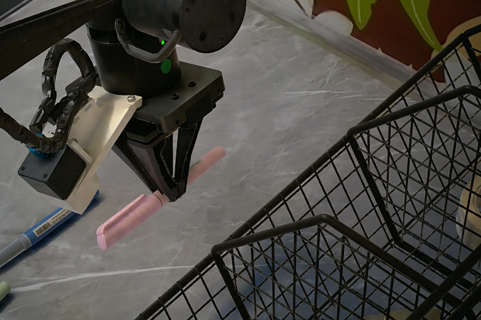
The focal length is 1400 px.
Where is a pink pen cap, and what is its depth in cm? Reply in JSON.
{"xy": [131, 216], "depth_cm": 100.9}
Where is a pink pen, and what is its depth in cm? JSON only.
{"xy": [198, 171], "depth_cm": 105.1}
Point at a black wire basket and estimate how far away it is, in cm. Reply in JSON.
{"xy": [413, 277], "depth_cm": 57.2}
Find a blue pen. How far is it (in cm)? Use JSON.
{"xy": [50, 223], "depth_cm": 111.5}
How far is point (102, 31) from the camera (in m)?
0.96
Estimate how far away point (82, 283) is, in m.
1.08
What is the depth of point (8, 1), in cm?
134.9
